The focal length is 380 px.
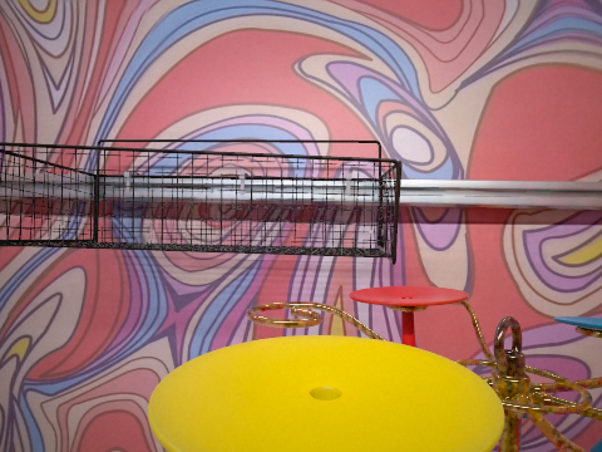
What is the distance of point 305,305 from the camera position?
0.733 ft

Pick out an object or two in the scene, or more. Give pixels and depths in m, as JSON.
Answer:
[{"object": "wine glass rack", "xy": [531, 394], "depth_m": 0.150}, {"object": "red wine glass", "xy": [389, 293], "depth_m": 0.262}]

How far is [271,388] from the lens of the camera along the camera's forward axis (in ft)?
0.295

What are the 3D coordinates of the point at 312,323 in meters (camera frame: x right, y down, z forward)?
(0.006, 0.045, 0.177)

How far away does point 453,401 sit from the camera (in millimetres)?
79

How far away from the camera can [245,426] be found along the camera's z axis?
2.78 inches

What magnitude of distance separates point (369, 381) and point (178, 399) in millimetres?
44

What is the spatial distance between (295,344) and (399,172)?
222mm

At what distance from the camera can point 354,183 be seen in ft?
1.507

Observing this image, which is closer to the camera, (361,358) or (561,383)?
(361,358)

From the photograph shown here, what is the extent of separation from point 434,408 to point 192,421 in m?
0.047

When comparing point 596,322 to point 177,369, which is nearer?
point 177,369

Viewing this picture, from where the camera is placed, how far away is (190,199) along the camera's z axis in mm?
485

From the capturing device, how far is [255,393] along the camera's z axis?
0.087 meters

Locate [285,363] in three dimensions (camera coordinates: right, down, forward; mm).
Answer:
(-4, 37, 105)

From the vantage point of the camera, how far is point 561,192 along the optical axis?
44.2 cm

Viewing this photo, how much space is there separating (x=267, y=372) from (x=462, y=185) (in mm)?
411

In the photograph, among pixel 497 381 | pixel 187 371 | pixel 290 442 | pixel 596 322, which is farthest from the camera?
pixel 596 322
